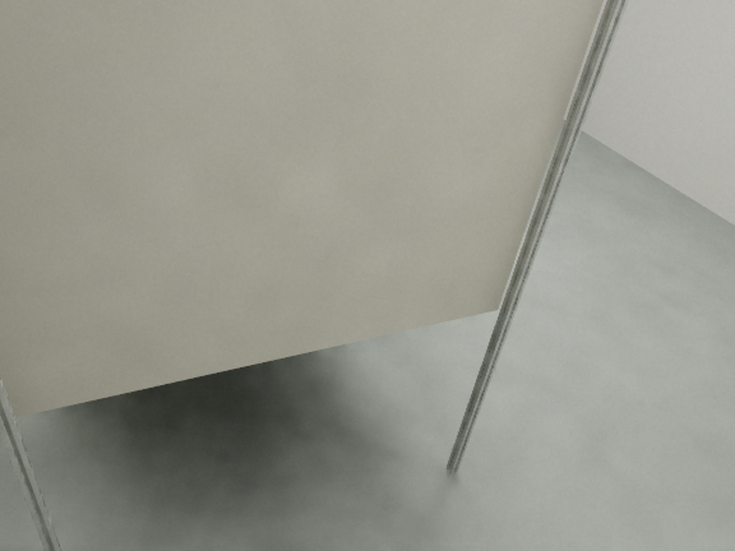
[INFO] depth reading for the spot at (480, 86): 1.37m
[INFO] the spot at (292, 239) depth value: 1.39m
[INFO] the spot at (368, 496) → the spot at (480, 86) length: 1.35m
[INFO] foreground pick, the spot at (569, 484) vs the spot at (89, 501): the spot at (89, 501)
